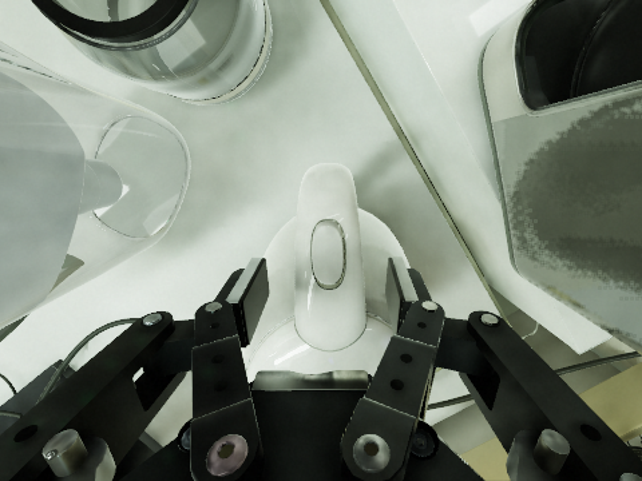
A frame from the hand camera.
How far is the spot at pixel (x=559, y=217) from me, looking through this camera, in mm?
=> about 165 mm
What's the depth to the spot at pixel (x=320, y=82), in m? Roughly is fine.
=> about 0.34 m
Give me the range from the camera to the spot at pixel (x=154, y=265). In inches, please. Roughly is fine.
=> about 16 in
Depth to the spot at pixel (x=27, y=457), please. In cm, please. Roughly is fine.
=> about 7 cm
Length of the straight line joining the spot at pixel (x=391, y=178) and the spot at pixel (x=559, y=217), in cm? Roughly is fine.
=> about 21 cm
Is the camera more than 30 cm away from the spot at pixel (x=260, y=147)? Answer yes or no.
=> yes
